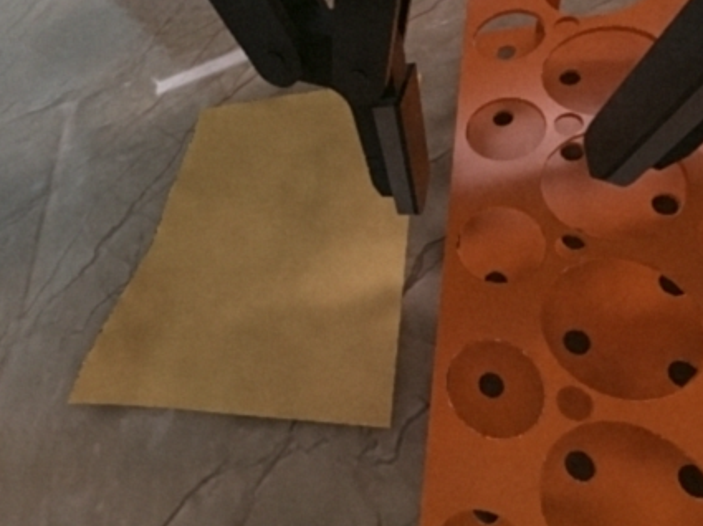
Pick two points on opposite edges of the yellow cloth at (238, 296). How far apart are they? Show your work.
Real size ≈ 17.1 cm
Edge pixels: (230, 413), (254, 99)
Apparent size = √((254 − 230)² + (413 − 99)²) = 315 px
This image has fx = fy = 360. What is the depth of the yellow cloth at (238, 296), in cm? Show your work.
Depth = focal length × real size ÷ apparent size = 360 × 17.1 ÷ 315 = 19.5 cm
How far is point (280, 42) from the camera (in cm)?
7.7
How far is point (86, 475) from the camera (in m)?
0.17
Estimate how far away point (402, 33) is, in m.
0.09
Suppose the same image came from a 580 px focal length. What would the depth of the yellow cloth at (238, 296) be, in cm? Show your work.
Depth = focal length × real size ÷ apparent size = 580 × 17.1 ÷ 315 = 31.5 cm
